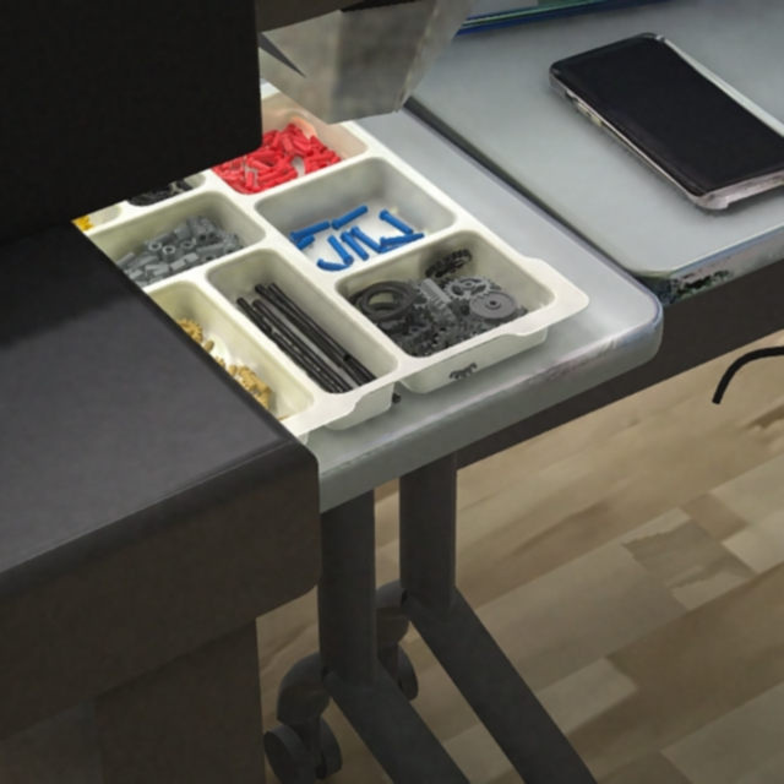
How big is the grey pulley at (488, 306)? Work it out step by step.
Actual size ≈ 2.4 cm
Edges: (469, 306), (516, 306)
Size in the image = 516 - 469 = 47 px
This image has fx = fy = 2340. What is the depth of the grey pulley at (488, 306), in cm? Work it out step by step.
Depth = focal length · actual size / size in the image = 2340 · 2.4 / 47 = 119.5 cm
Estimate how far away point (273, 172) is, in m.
1.30
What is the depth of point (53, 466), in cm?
46.8
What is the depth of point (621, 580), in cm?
196.0
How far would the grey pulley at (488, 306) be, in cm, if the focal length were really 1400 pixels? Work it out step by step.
Depth = focal length · actual size / size in the image = 1400 · 2.4 / 47 = 71.5 cm
